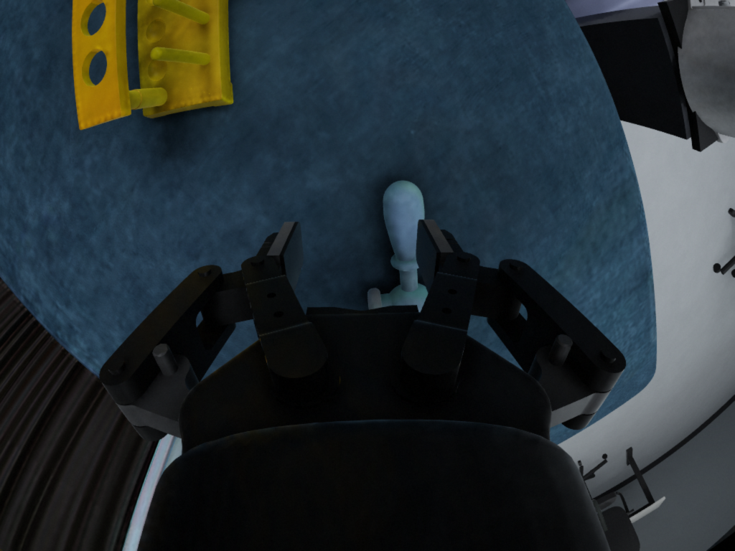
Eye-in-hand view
The depth of the point at x=487, y=99 is 9 inches.
The range from the camera to the yellow test tube rack at x=181, y=38 is 7 inches.
The camera is separated from the point at x=466, y=328 by 3 inches.
In this image, the depth of the point at x=125, y=501 is roughly 13 inches.
From the viewpoint of this photo, the point at x=161, y=84 is 7 inches away.
